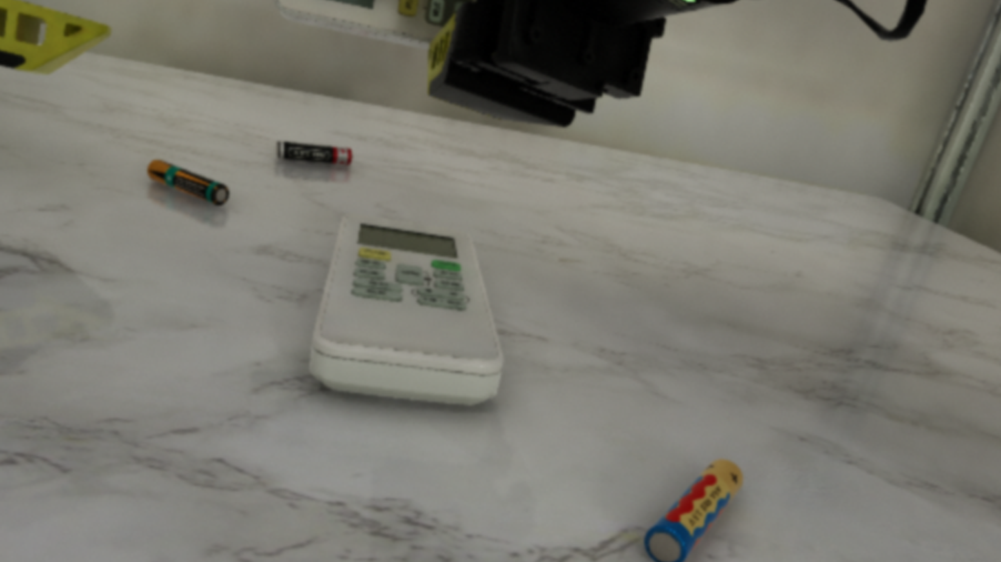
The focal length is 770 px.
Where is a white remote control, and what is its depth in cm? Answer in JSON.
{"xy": [395, 264], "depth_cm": 27.6}
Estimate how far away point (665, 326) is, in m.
0.33
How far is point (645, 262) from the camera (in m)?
0.41
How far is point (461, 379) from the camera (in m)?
0.22
